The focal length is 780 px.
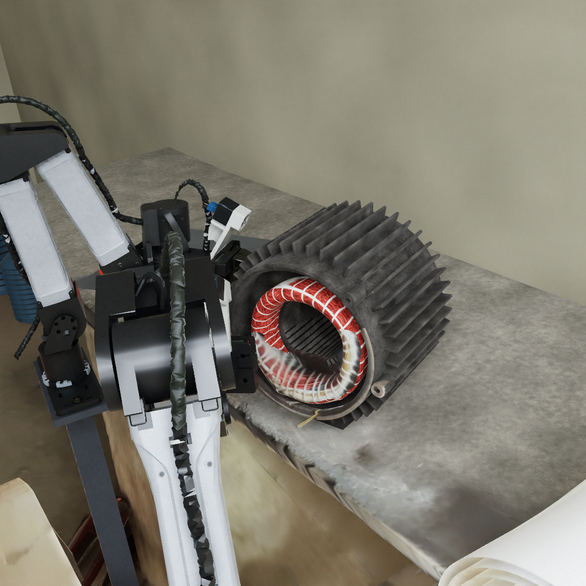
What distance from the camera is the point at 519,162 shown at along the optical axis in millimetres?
1306

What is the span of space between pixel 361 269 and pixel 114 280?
0.42 meters

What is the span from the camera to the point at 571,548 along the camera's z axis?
50.0 centimetres

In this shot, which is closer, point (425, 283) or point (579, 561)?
point (579, 561)

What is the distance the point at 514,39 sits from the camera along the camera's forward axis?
4.037 feet

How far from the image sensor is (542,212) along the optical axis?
129.8 centimetres

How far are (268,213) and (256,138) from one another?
11.05 inches

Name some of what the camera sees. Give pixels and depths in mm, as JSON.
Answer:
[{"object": "motor stator", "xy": [351, 330], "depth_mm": 930}]

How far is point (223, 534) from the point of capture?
0.53m

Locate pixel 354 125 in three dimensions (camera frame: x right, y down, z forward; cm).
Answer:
(13.0, -35.4, 165.2)

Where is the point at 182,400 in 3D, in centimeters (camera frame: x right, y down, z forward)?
(-7.3, 7.1, 51.7)

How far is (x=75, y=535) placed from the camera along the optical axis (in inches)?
67.53

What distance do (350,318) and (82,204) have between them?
1.460ft

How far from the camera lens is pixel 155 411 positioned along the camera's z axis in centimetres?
53.4

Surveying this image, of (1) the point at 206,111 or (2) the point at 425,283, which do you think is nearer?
(2) the point at 425,283

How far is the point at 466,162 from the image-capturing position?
4.624ft

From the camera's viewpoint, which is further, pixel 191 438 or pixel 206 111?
pixel 206 111

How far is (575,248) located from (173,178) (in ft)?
4.08
